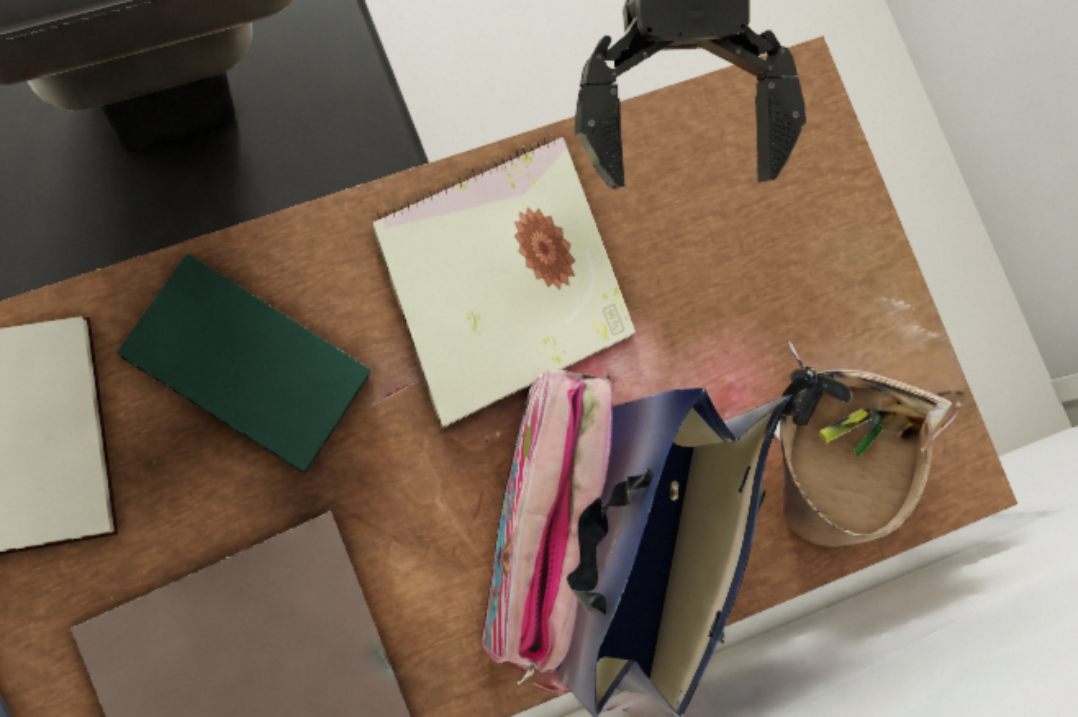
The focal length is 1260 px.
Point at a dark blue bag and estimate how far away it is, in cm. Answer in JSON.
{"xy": [638, 577], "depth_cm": 113.7}
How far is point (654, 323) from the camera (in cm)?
118.6
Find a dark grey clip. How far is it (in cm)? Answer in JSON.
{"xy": [798, 406], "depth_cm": 103.4}
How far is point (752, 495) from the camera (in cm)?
92.1
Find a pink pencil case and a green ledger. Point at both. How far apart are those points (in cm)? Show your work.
Pink pencil case: at (528, 563), depth: about 101.8 cm
Green ledger: at (233, 380), depth: about 110.4 cm
Gap in the image plane: about 29.5 cm
Depth gap = 110.4 - 101.8 = 8.6 cm
Total distance = sqrt(gap in the image plane^2 + depth gap^2) = sqrt(29.5^2 + 8.6^2) = 30.7 cm
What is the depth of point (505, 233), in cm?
116.5
